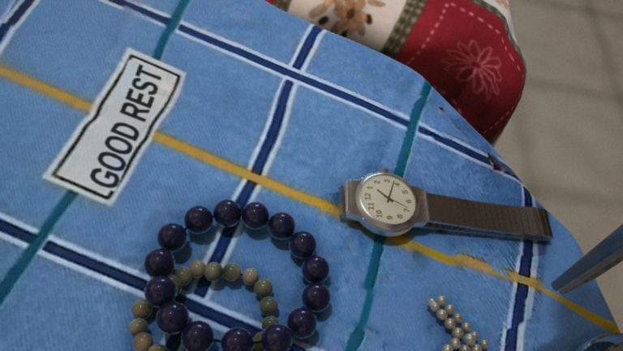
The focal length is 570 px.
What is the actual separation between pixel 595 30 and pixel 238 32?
1.402m

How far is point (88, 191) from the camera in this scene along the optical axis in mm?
294

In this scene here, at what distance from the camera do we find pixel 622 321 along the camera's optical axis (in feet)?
3.354

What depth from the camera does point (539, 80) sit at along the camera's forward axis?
1.341 meters

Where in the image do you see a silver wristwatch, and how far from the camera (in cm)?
(374, 201), 30.9 cm

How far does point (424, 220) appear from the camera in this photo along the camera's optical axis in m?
0.312

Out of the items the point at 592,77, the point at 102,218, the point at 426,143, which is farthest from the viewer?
the point at 592,77

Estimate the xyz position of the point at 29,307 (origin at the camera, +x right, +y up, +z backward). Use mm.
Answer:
(-128, -60, -257)

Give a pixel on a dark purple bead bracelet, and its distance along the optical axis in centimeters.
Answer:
(175, 240), 27.2 centimeters

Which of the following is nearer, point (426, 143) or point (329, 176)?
point (329, 176)

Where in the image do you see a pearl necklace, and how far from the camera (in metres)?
[467, 340], 0.281 metres

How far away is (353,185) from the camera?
1.033ft

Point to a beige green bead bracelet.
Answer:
[184, 276]

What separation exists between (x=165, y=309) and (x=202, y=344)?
2.2 centimetres

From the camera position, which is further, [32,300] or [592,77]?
[592,77]

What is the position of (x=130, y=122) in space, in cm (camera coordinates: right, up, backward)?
(-10.3, 3.0, -32.3)

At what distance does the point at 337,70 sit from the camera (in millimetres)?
377

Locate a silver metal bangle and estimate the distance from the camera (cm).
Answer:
[612, 337], 29.7 cm

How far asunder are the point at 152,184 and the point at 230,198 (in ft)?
0.138

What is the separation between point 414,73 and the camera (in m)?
0.391

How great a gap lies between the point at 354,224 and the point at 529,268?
0.103m

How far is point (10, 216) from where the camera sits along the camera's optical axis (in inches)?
10.97
